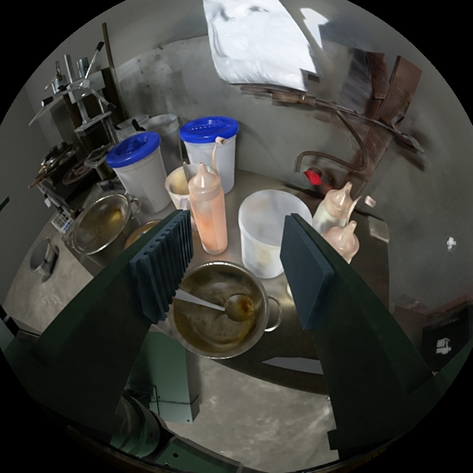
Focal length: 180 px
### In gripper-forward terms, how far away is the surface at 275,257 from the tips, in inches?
8.8

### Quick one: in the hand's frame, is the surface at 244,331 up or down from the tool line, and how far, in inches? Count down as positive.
11.9

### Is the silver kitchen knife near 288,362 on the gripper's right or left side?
right

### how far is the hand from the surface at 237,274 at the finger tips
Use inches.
13.0

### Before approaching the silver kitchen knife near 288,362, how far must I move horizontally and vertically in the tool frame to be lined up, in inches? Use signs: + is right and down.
[4.6, 14.5]

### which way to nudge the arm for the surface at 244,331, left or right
right

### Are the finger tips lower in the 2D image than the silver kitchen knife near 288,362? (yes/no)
no

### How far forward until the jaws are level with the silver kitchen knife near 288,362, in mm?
109

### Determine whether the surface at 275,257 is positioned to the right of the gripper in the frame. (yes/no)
yes

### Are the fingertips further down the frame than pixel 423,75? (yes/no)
yes

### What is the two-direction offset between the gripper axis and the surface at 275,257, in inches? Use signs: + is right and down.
[2.8, 5.7]

